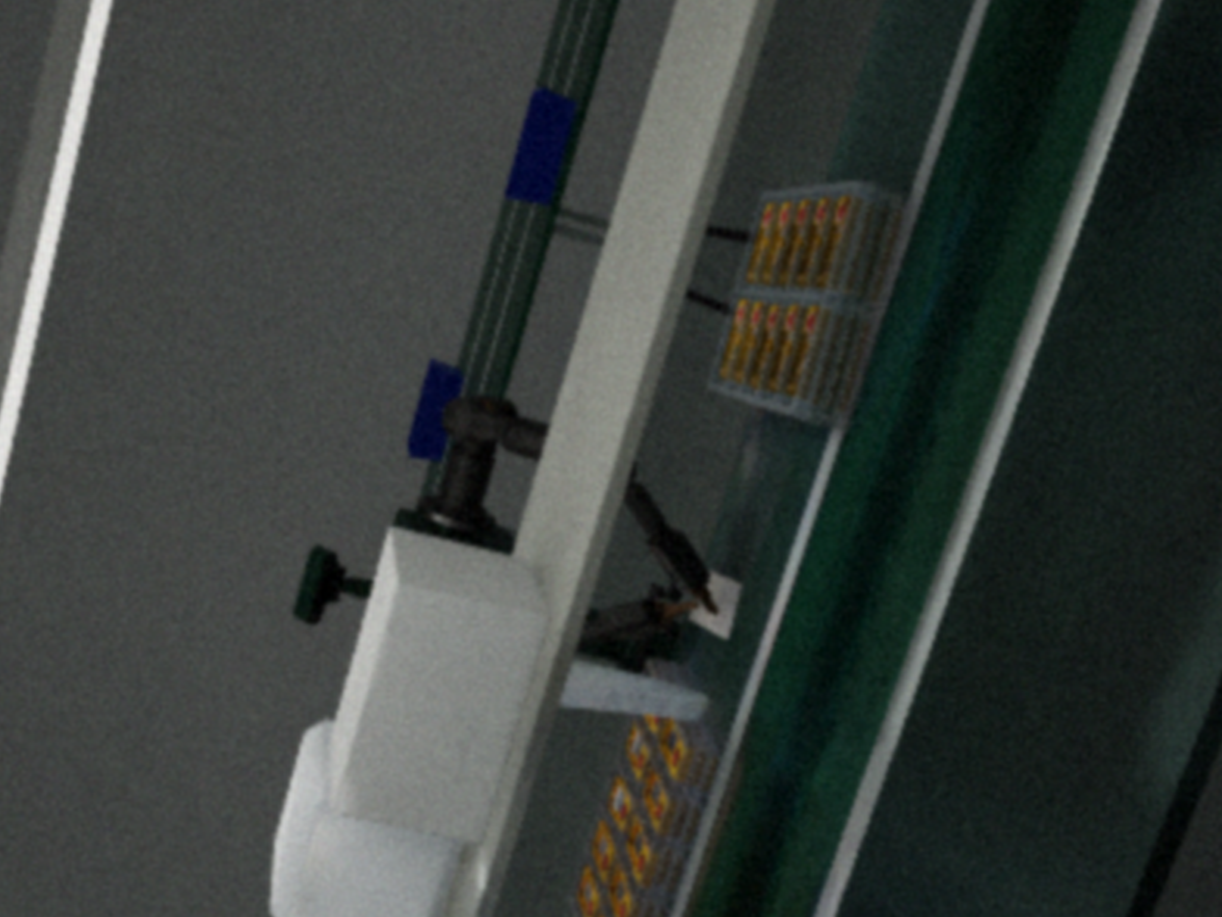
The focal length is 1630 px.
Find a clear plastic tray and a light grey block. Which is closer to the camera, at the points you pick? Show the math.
Clear plastic tray: at (628, 771), depth: about 287.9 cm
Light grey block: at (394, 743), depth: about 205.8 cm
Comparison: 205.8 < 287.9
Answer: light grey block
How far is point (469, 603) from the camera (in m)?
2.025
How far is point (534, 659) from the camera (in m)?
2.056
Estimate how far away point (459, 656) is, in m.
2.041
